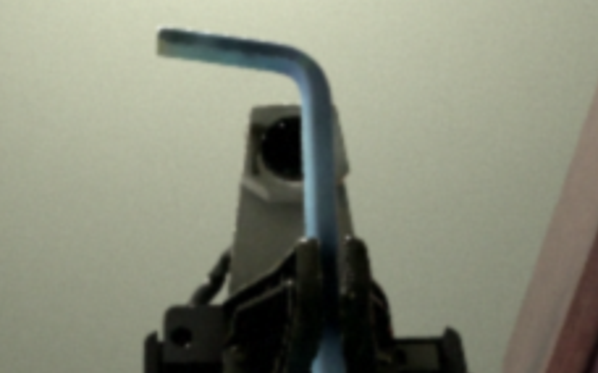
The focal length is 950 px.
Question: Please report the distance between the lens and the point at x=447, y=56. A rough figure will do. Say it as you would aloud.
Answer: One hundred forty-two centimetres

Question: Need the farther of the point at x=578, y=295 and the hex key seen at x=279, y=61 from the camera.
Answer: The point at x=578, y=295

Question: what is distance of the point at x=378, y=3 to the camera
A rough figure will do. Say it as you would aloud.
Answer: One hundred forty-one centimetres

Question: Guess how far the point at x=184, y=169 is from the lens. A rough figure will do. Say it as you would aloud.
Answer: One hundred fifty-two centimetres

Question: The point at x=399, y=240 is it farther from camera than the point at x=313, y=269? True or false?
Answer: True

